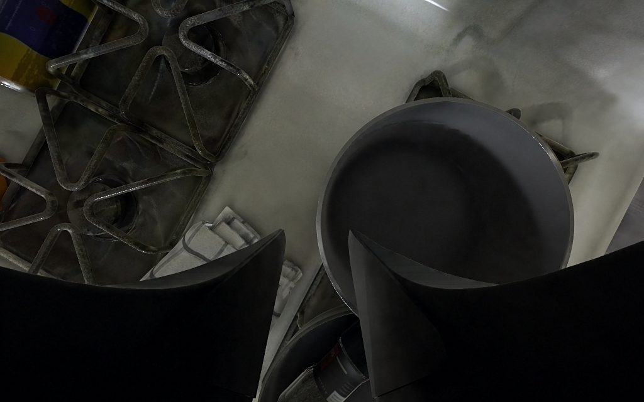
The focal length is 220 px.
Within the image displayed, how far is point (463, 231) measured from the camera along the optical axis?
224mm

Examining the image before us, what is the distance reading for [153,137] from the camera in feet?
0.891

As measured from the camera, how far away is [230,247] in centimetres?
24.6

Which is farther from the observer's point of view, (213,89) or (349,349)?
(213,89)

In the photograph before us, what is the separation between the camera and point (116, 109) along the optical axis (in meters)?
0.274

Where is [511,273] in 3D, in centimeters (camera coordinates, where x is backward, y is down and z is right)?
(-17.1, 5.6, 14.7)

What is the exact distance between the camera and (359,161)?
0.225 m

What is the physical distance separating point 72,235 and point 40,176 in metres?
0.124

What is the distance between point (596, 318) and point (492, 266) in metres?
0.221

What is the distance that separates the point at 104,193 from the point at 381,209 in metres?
0.298

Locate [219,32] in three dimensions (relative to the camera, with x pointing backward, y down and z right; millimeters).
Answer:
(-294, -224, -136)

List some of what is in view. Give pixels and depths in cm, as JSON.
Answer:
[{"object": "grate", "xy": [113, 5], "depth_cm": 24.4}]

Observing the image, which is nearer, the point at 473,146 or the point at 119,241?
the point at 473,146

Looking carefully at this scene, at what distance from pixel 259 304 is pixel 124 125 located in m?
0.293

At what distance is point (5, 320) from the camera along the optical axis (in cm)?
1.8

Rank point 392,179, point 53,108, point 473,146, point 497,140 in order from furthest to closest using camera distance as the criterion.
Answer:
point 53,108 → point 392,179 → point 473,146 → point 497,140

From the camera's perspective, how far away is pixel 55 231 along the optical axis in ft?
0.793

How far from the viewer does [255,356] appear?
0.079 meters
